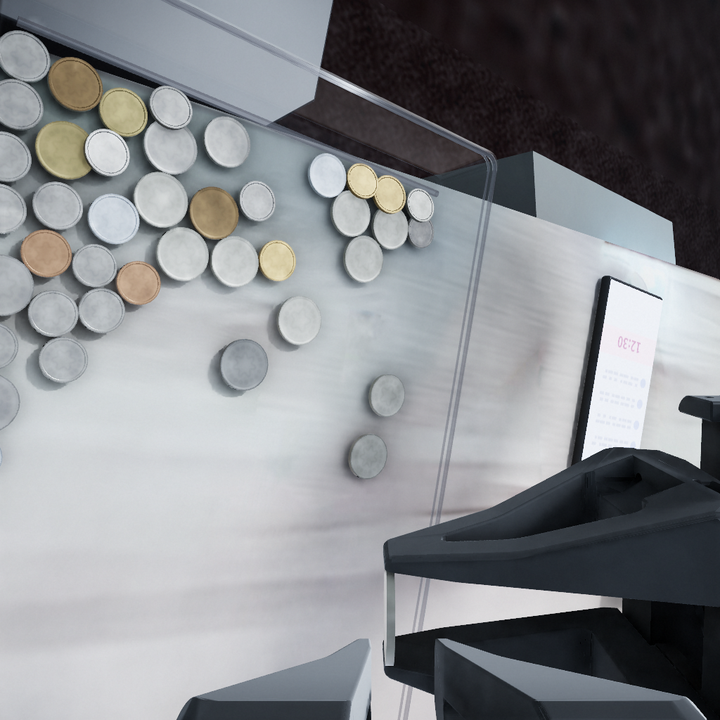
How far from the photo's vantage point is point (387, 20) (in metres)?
1.259

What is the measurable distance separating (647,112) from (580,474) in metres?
1.833

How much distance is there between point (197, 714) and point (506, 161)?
61.2cm

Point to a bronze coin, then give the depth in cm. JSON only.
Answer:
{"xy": [70, 74], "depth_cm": 27.1}

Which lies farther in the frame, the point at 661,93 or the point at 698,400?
the point at 661,93

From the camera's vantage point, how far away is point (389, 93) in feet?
4.173

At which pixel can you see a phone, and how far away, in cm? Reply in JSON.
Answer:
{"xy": [619, 370], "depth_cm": 48.9}

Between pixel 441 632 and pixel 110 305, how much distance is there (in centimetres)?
19.1

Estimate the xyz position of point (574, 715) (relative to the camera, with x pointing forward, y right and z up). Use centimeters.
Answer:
(7.1, 2.3, -3.8)

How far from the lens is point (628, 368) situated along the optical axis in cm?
49.5

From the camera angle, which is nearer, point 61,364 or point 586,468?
point 586,468

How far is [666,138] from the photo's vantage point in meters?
1.799

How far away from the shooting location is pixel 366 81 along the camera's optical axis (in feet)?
4.073

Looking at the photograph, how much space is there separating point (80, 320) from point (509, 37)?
1.416 metres

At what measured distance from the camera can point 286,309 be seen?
0.333 m

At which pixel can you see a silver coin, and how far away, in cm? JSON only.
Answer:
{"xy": [388, 647], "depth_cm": 15.6}

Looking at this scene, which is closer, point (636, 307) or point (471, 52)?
point (636, 307)

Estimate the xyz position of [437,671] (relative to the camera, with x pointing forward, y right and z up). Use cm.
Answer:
(13.9, 1.6, -6.5)

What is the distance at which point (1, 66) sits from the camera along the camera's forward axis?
0.257 metres

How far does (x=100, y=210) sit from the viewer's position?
280 mm

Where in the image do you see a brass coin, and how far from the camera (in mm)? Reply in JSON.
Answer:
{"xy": [63, 148], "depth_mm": 271}

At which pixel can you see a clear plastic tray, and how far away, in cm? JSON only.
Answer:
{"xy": [144, 524], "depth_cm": 30.1}
